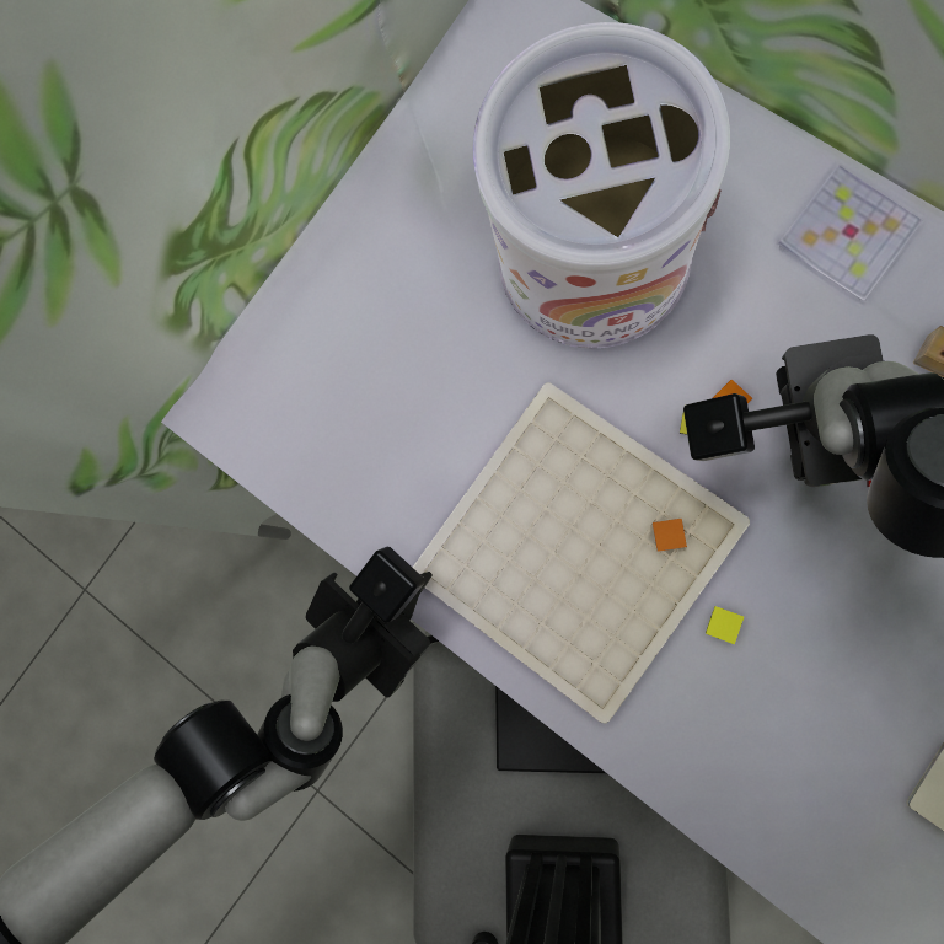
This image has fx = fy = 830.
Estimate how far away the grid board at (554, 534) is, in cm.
74.3
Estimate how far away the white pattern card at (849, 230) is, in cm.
74.0
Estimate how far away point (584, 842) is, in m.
1.203
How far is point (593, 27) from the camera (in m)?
0.591
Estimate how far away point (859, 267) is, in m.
0.752
